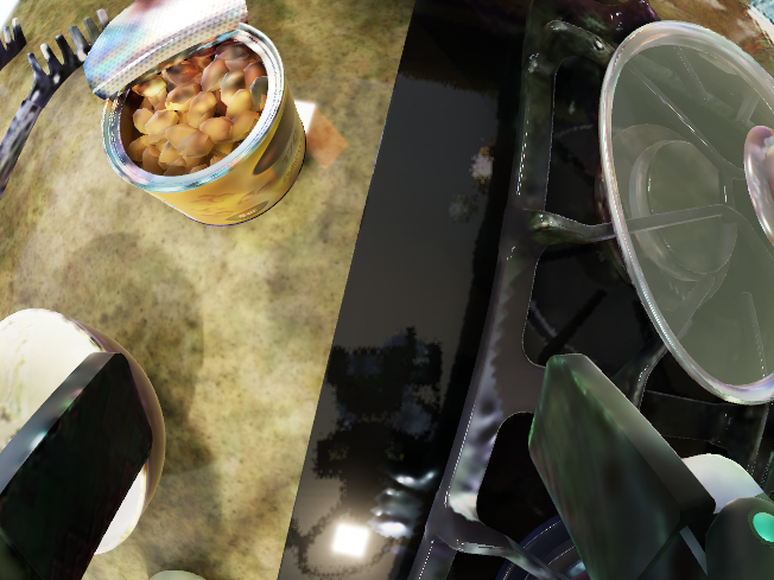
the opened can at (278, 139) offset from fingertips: 1.1 inches left, then 1.7 inches up, then 4.2 inches forward.
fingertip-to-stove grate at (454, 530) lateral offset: 1.7 inches right.
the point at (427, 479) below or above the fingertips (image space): Below.
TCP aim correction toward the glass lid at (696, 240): 5.1 inches right, then 0.8 inches up.
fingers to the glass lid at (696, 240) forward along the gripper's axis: 2.0 inches.
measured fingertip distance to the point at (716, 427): 8.8 inches.
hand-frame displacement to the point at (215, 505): 2.8 inches left, then 5.3 inches down, then 3.1 inches forward.
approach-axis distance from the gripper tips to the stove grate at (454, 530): 1.4 inches.
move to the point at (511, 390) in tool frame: 2.8 inches right, then 2.2 inches down, then 2.9 inches forward.
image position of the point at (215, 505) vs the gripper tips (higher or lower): Lower.
